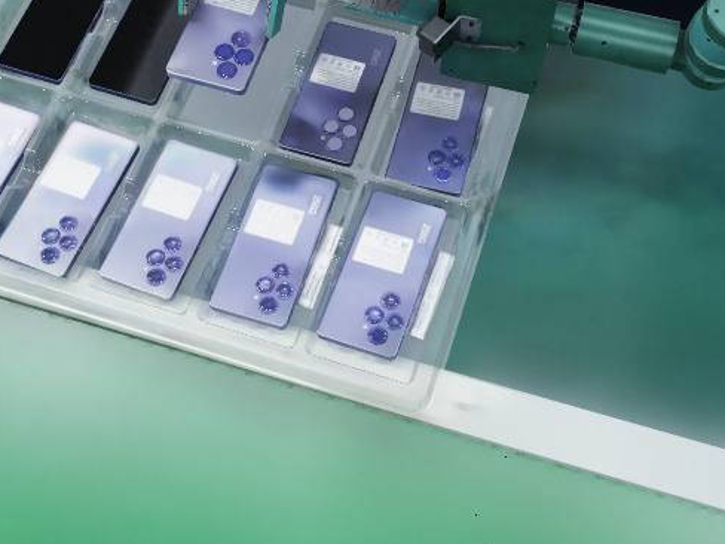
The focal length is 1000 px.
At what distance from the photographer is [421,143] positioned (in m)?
1.014

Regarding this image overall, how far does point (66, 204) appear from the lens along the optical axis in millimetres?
994

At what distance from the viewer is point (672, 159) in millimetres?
1015

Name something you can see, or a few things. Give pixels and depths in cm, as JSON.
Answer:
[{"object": "clear plastic tray", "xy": [186, 107], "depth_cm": 105.0}, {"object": "purple phone", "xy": [337, 66], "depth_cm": 105.6}]

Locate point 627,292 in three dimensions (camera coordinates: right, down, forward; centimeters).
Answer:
(25.2, 1.9, 95.8)

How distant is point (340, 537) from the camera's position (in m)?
0.878

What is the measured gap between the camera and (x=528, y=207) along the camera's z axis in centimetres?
99.7

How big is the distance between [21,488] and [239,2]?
1.618 feet

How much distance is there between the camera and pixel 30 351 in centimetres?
95.4

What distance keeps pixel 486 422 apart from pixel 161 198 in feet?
1.266

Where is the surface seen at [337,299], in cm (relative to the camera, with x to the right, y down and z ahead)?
(-2.3, 2.6, 94.6)

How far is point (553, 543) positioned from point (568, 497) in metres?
0.043

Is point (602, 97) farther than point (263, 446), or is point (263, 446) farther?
point (602, 97)

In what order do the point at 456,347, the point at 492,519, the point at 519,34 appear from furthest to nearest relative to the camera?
the point at 456,347, the point at 492,519, the point at 519,34

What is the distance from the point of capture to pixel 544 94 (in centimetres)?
105.0

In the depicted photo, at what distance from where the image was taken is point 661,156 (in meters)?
1.017

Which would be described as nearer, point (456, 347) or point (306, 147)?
point (456, 347)

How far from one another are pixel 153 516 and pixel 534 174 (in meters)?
0.492
